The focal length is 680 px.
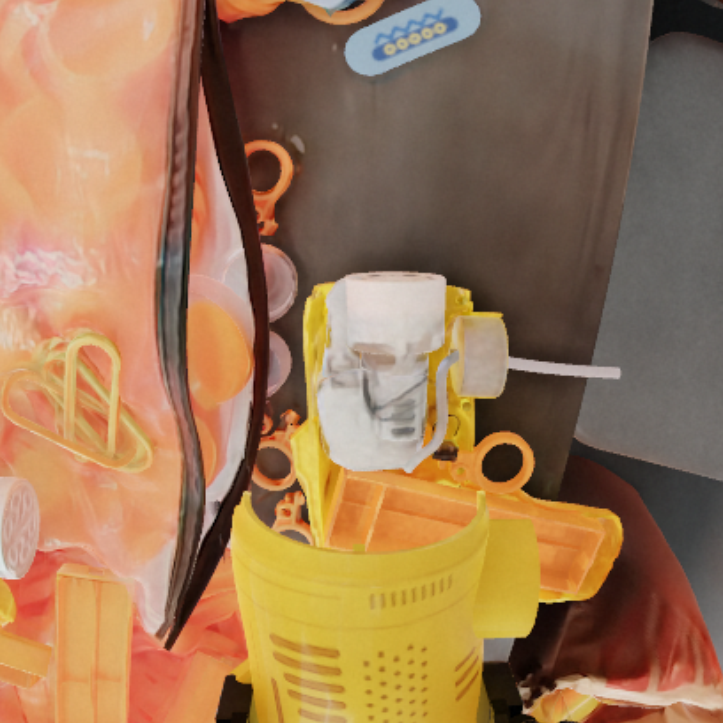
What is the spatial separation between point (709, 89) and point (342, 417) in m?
0.603

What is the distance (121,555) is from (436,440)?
12.5cm

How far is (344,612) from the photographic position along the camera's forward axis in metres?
0.126

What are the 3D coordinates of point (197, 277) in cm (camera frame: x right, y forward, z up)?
(-5.9, 24.2, 3.1)

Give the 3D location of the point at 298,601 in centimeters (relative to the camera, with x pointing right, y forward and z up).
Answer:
(-1.3, 12.8, -4.7)

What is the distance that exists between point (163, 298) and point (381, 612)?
0.361ft

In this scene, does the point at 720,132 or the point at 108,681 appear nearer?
the point at 108,681

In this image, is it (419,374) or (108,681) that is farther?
(108,681)

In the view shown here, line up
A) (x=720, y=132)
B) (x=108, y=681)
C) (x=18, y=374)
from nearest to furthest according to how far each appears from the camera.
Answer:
1. (x=18, y=374)
2. (x=108, y=681)
3. (x=720, y=132)

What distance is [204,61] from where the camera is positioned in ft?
0.685

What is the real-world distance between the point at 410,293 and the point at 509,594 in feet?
0.355

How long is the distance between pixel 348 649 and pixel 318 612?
0.010 metres

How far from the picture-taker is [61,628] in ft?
0.799

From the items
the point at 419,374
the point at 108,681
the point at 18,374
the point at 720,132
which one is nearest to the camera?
the point at 18,374

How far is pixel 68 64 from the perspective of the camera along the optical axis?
18.4cm

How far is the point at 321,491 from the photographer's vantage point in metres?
0.263

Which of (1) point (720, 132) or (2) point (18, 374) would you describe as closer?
(2) point (18, 374)

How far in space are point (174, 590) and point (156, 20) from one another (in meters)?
0.204

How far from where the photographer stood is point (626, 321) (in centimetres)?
68.6

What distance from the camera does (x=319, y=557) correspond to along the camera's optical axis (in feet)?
0.413

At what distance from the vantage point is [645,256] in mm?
665

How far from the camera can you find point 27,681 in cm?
24.6

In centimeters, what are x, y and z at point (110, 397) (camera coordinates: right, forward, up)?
(-8.0, 20.8, -1.0)
